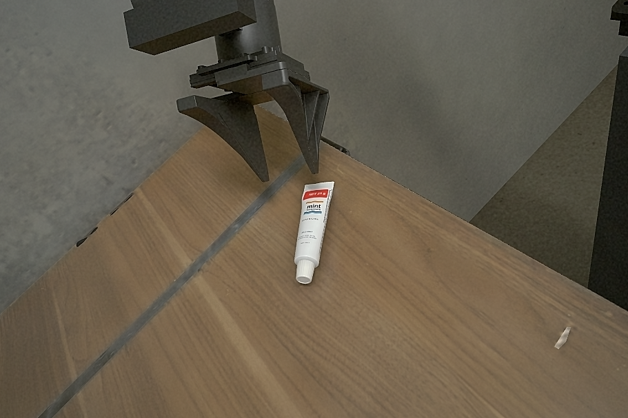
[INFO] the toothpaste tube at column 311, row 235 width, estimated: 0.027 meters.
